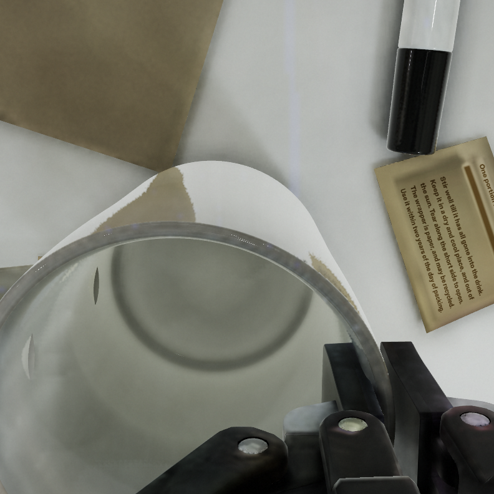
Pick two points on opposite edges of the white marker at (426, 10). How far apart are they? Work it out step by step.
Physical size ~ 1.9 cm
Endpoints: (403, 7), (458, 14)
Size in the image = sqrt((458 - 403)**2 + (14 - 7)**2) = 55 px
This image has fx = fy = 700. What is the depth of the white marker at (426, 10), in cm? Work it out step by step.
Depth = focal length * physical size / size in the image = 700 * 1.9 / 55 = 24.2 cm
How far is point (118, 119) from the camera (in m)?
0.253
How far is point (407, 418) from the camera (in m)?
0.142
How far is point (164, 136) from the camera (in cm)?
25.6
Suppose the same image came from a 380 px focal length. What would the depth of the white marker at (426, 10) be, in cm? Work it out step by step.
Depth = focal length * physical size / size in the image = 380 * 1.9 / 55 = 13.1 cm
